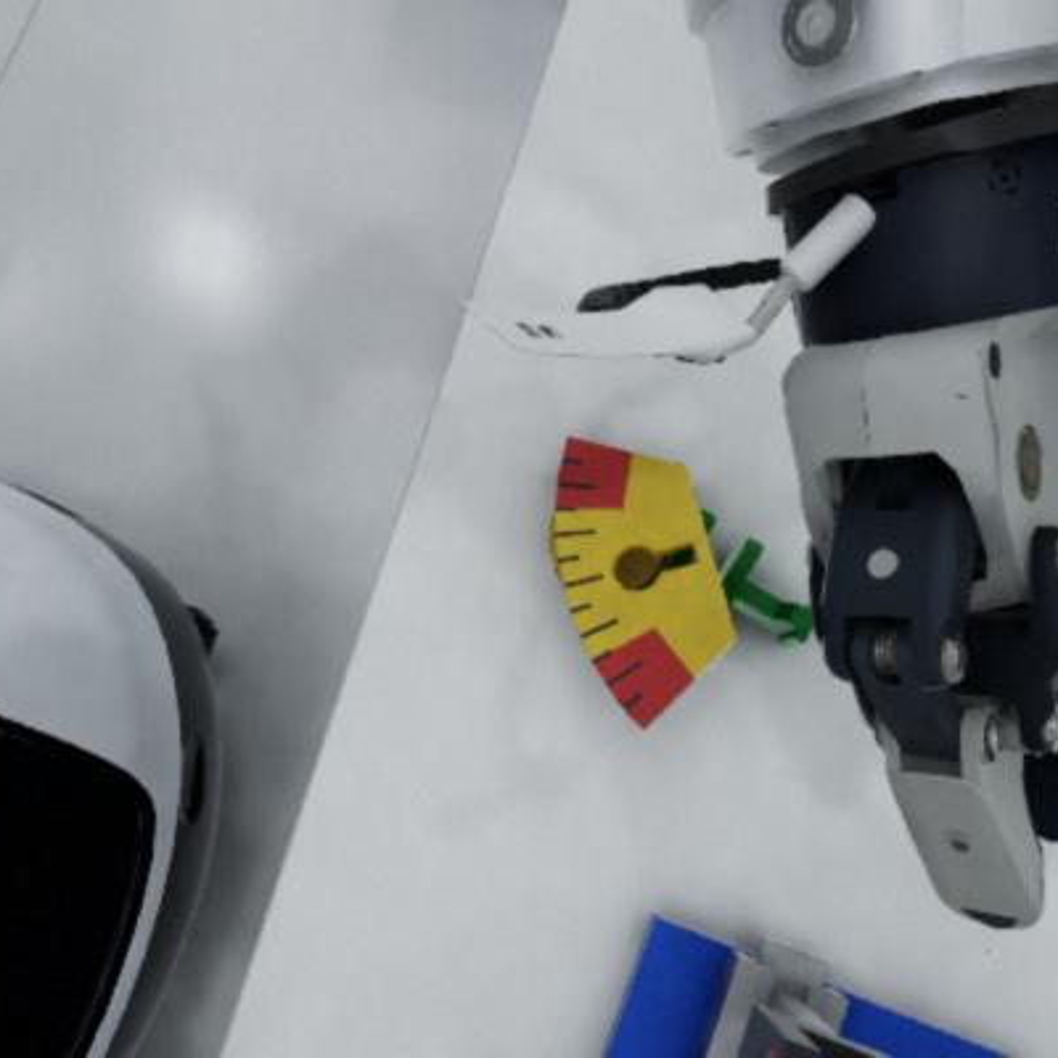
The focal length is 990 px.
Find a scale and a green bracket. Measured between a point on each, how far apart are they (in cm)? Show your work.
Scale: pixel (649, 495), depth: about 31.8 cm
Green bracket: pixel (739, 593), depth: about 32.6 cm
Gap across the image: about 4.4 cm
Depth gap = 32.6 - 31.8 = 0.8 cm
Total distance = sqrt(gap across the image^2 + depth gap^2) = sqrt(4.4^2 + 0.8^2) = 4.5 cm
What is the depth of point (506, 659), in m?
0.330
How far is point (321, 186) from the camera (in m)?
1.120
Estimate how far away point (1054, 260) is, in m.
0.165
